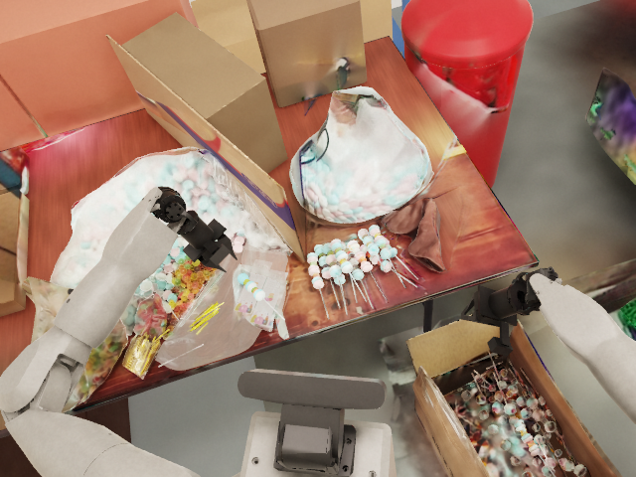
Need the camera-distance difference: pixel (x=524, y=302) minus pixel (x=130, y=471). Give it in feet. Answer: 1.1
Estimate the distance that separates the candy skewer near (x=530, y=441) and the printed sleeve near (x=241, y=304). Give it in feet. Answer: 2.7
What's the distance from my viewpoint to the printed sleeve near (x=241, y=304) in feet? Answer: 4.5
